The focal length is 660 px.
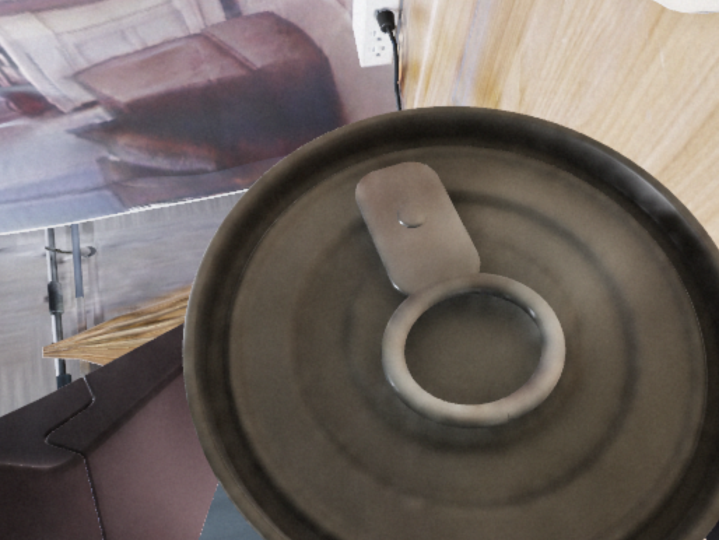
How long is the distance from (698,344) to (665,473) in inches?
0.66

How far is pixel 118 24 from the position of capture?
771 millimetres

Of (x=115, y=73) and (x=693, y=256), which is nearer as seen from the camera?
(x=693, y=256)

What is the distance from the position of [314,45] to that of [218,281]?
0.924 meters

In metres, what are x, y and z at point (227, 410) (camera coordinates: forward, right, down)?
(0.077, -0.016, 0.017)

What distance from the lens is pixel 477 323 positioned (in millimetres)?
82

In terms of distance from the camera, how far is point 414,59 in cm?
77.9

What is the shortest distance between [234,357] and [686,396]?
0.176 feet

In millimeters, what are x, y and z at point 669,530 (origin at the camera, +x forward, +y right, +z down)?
(69, 33, 28)

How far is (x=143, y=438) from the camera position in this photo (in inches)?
2.85

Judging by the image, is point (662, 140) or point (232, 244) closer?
point (232, 244)

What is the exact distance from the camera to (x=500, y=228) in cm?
9.0

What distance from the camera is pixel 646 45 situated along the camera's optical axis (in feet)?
1.013

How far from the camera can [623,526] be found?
6.9 cm

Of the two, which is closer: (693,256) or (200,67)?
(693,256)

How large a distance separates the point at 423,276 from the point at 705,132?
0.244 m

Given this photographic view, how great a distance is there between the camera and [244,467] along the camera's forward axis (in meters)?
0.074
